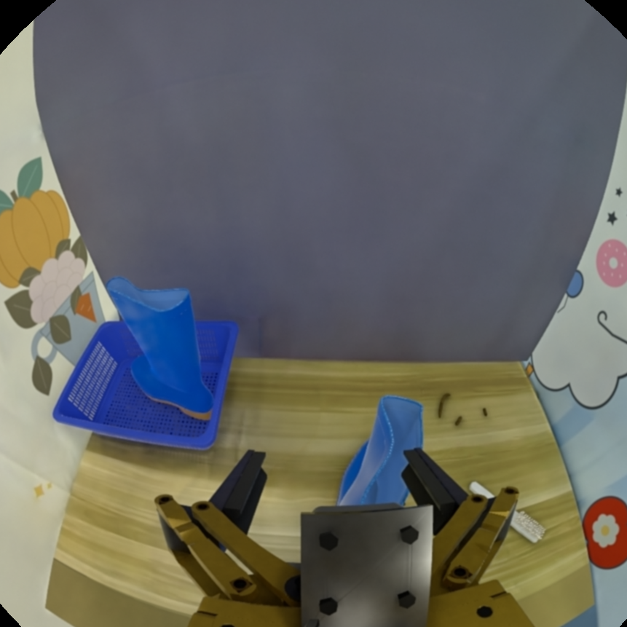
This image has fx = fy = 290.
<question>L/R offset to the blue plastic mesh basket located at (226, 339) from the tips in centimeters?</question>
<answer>left: 19.9 cm</answer>
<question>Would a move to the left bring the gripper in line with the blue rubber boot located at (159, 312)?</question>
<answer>yes</answer>
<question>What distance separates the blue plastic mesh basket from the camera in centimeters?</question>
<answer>~56.4 cm</answer>
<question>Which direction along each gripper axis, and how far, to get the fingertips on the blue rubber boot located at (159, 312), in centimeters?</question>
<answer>left: 20.3 cm, up: 10.9 cm, forward: 12.2 cm</answer>
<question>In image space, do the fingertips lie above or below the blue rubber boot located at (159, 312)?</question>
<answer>below</answer>
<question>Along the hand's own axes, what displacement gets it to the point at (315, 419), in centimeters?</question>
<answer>left: 1.8 cm, down: 7.7 cm, forward: 32.5 cm</answer>
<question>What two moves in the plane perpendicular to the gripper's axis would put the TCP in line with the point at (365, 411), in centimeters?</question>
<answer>right: 7.6 cm, down: 6.7 cm</answer>
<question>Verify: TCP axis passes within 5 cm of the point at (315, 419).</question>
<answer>no</answer>
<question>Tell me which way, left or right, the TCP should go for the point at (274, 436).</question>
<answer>left</answer>
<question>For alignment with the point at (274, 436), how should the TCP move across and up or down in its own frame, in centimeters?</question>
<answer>left: 9.2 cm, down: 10.1 cm</answer>
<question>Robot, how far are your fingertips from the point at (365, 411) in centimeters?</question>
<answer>~35.7 cm</answer>
